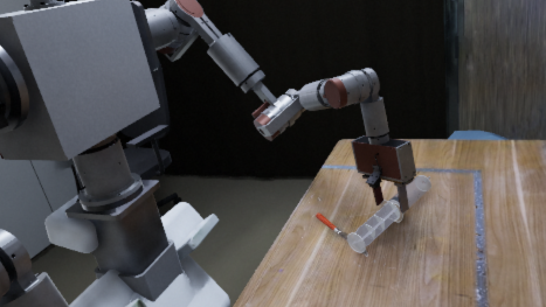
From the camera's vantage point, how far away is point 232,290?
2.276 meters

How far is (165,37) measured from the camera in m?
1.137

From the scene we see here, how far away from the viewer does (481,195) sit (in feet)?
3.562

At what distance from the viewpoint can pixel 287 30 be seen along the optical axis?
2727mm

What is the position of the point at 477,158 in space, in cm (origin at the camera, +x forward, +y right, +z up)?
(126.0, 61.9, -1.2)

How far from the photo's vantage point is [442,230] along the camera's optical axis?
99.2cm

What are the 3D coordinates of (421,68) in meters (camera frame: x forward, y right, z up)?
(2.506, 0.896, 0.507)

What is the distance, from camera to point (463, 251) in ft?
3.001

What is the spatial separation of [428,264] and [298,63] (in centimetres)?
206.5

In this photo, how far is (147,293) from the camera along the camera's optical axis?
1.064 metres

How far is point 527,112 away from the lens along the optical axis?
7.974 ft

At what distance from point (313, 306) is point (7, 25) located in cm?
72.6

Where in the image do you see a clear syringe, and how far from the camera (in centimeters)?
[382,221], 100.7 centimeters

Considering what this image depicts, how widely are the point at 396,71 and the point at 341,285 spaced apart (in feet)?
6.364
